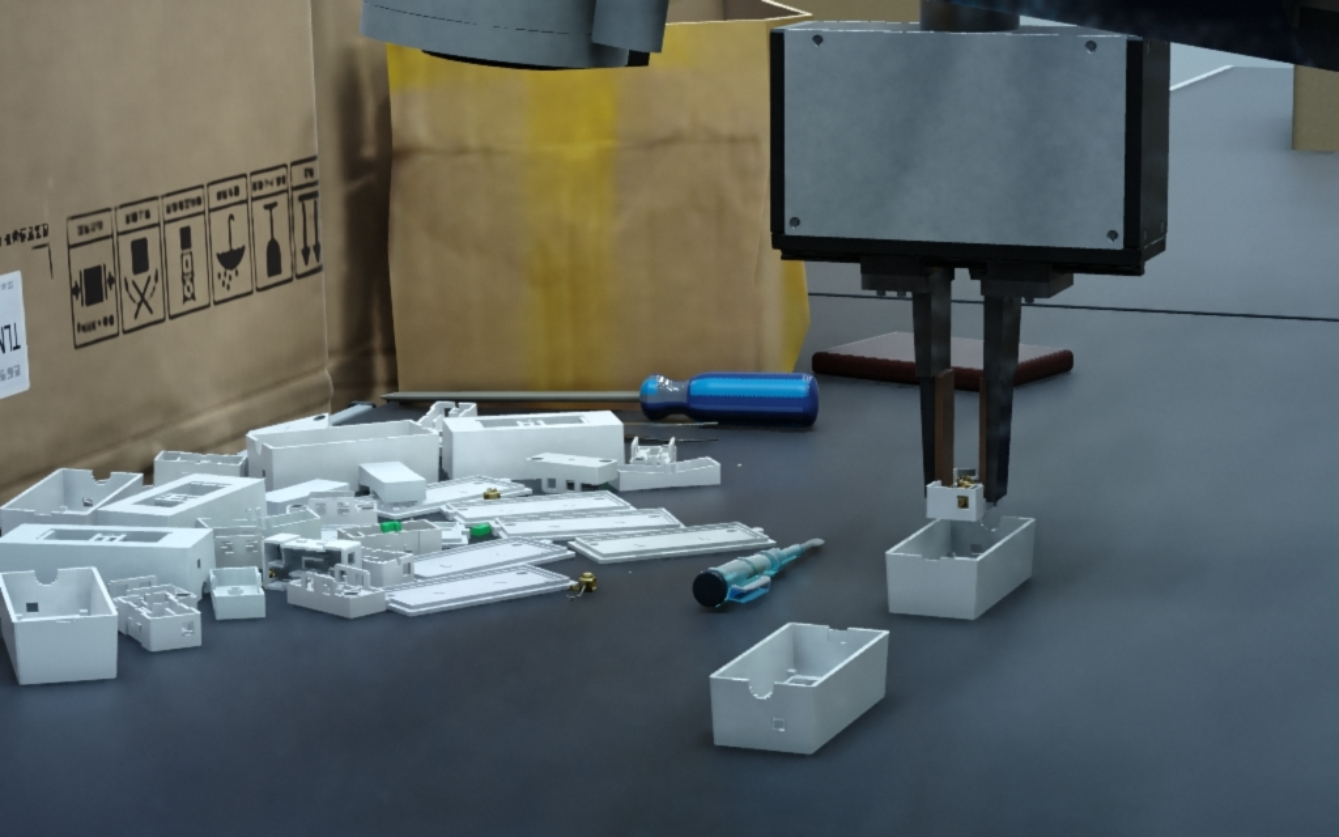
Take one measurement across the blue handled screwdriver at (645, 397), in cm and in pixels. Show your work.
Real size: about 21.7 cm
Endpoints: (393, 393), (818, 400)
Size in the image = sqrt((818 - 393)^2 + (400 - 393)^2) = 425 px
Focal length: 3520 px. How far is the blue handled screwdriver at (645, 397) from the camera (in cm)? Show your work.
Depth = focal length * real size / size in the image = 3520 * 21.7 / 425 = 179.7 cm
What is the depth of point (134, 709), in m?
1.188
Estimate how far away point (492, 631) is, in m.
1.292
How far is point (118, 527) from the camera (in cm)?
136.2
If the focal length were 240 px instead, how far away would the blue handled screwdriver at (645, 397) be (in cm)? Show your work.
Depth = focal length * real size / size in the image = 240 * 21.7 / 425 = 12.3 cm
